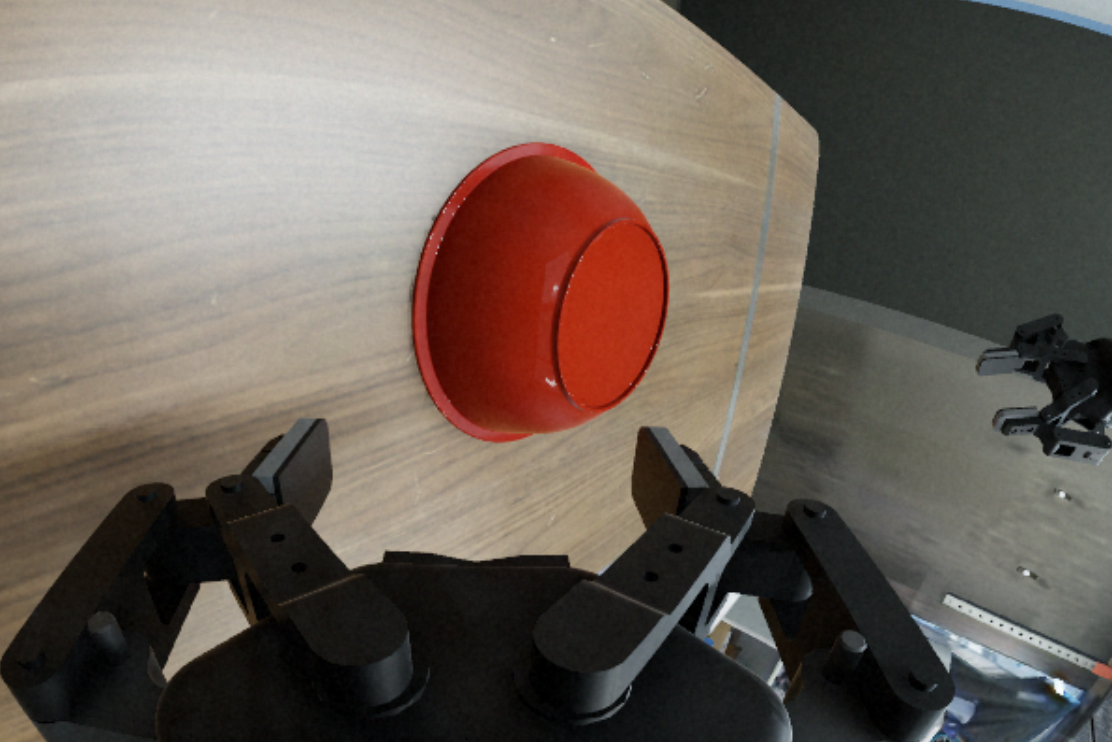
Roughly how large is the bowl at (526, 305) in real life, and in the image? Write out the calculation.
Actual size ≈ 13.9 cm
Edge pixels: (507, 147), (566, 429)
Apparent size = √((566 - 507)² + (429 - 147)²) = 288 px
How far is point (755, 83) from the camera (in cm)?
41.3
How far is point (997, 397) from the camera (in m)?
1.255
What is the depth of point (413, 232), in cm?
21.9
